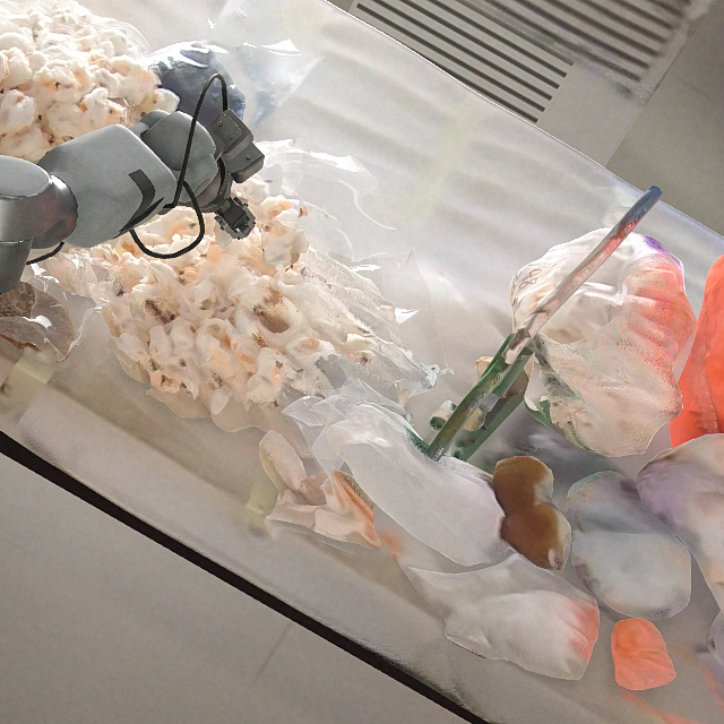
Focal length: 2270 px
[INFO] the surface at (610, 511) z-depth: 2.95 meters
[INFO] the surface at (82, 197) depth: 2.26 meters
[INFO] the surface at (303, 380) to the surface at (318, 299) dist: 0.12 meters
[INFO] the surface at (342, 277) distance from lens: 2.98 meters
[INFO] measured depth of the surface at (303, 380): 2.79 meters
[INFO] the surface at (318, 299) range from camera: 2.85 meters
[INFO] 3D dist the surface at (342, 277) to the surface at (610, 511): 0.46 meters
